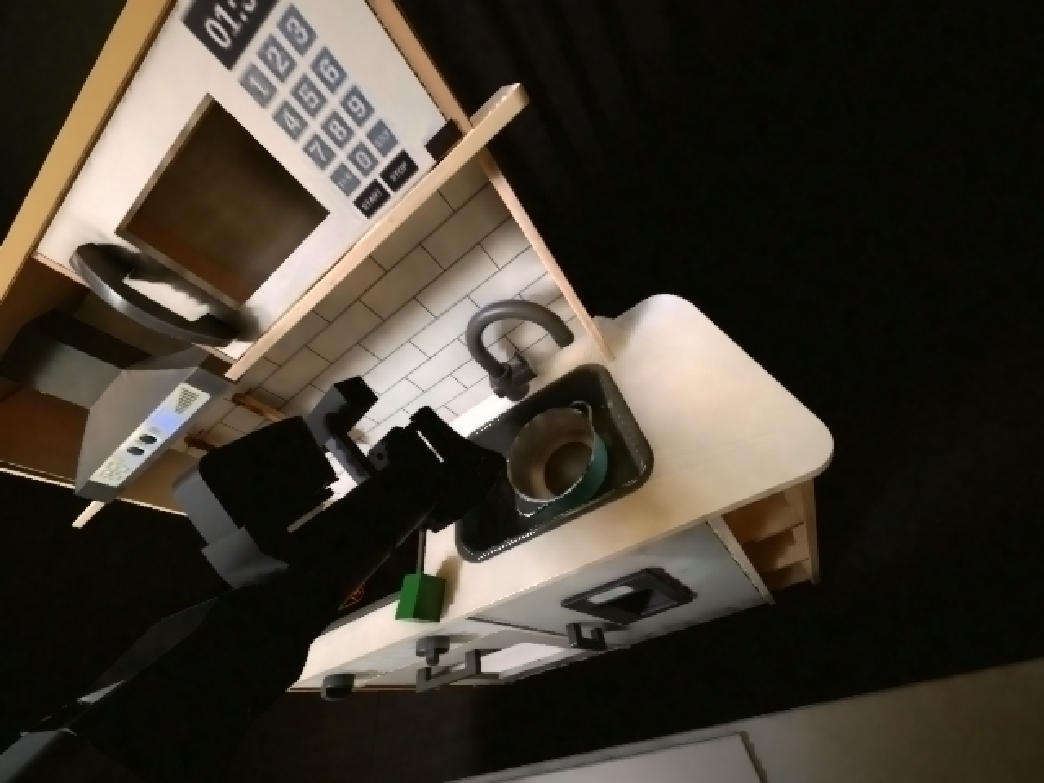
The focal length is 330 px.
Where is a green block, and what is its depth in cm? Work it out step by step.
Position in the image: (423, 596)
Edges: (400, 594), (443, 601)
Size in the image = √((443 - 400)² + (601 - 594)²) = 44 px
Actual size ≈ 4.5 cm
Depth = focal length · actual size / size in the image = 330 · 4.5 / 44 = 33.8 cm
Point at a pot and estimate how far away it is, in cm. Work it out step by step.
Position in the image: (568, 457)
Edges: (509, 476), (603, 445)
Size in the image = √((603 - 509)² + (476 - 445)²) = 99 px
Actual size ≈ 12.1 cm
Depth = focal length · actual size / size in the image = 330 · 12.1 / 99 = 40.3 cm
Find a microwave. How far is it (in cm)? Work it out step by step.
Position in the image: (269, 141)
Edges: (95, 293), (375, 13)
Size in the image = √((375 - 95)² + (293 - 13)²) = 396 px
Actual size ≈ 25.0 cm
Depth = focal length · actual size / size in the image = 330 · 25.0 / 396 = 20.8 cm
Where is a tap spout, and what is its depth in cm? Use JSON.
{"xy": [542, 317], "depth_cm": 33.7}
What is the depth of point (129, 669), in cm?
13.3
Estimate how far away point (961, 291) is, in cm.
68.5
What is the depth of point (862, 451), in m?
0.64
